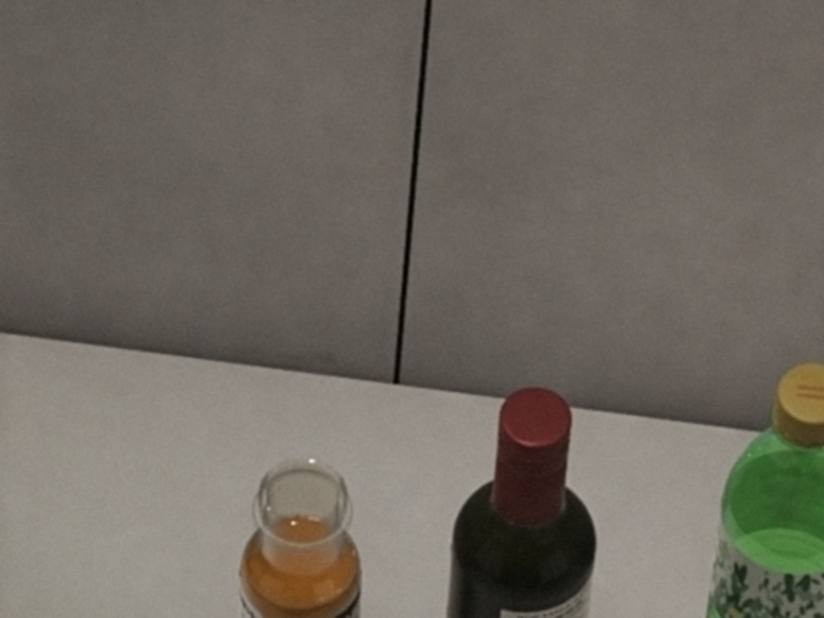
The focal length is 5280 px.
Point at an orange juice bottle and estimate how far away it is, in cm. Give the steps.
Position in the image: (293, 497)
Edges: (239, 585), (360, 587)
Size in pixels = √((360 - 239)² + (587 - 585)²) = 121 px
Physical size ≈ 5.0 cm
Depth = focal length · physical size / size in pixels = 5280 · 5.0 / 121 = 218.2 cm
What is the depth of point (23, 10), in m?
2.23
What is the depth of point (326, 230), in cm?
233.4
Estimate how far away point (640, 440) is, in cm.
241.1
